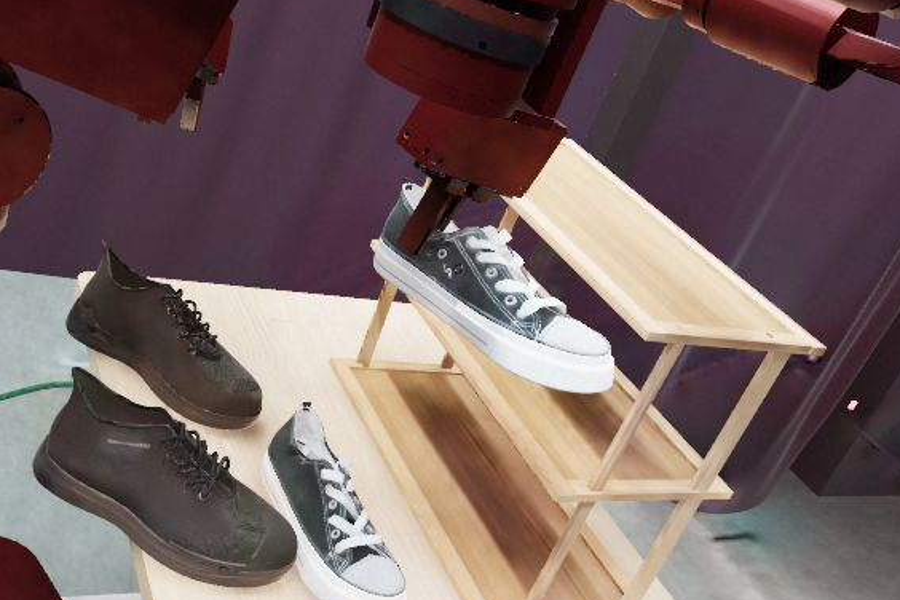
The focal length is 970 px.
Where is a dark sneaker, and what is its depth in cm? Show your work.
Position in the image: (213, 540)
Edge pixels: (55, 417), (290, 568)
Span in pixels = √((290 - 55)² + (568 - 417)²) = 279 px
Actual span ≈ 26.7 cm
Distance from the camera = focal length × actual span / span in pixels = 970 × 26.7 / 279 = 92.8 cm
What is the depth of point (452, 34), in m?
0.453
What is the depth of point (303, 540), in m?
0.961
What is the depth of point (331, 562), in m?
0.932
